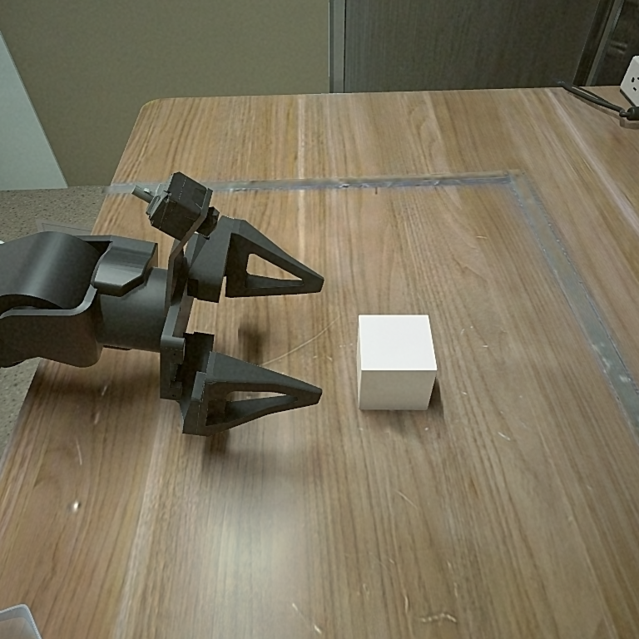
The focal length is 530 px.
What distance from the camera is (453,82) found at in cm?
195.5

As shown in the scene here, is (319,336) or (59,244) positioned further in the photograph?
(319,336)

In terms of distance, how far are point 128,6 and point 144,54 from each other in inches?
5.73

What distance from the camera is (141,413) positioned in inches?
15.82

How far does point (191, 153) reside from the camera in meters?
0.645

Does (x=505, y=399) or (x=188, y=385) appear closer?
(x=188, y=385)

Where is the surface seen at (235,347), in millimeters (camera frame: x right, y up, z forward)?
(-71, -23, 443)

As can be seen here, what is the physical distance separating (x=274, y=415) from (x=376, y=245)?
0.699ft

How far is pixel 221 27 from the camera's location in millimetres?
1708

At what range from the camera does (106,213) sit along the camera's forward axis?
0.568 m

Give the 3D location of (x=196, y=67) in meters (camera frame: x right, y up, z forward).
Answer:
(-0.417, 0.855, 1.798)

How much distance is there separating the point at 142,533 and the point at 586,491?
11.59 inches

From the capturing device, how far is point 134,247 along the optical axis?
1.154ft

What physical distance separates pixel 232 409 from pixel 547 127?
56.5 centimetres

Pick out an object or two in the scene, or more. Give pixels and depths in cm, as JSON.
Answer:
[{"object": "white power outlet box", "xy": [631, 91], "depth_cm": 70.4}, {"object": "small white box", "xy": [393, 349], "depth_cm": 37.4}]

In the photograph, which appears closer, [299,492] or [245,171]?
[299,492]

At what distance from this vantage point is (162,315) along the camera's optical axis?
0.332 metres

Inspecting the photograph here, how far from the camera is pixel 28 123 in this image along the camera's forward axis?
75.10 inches
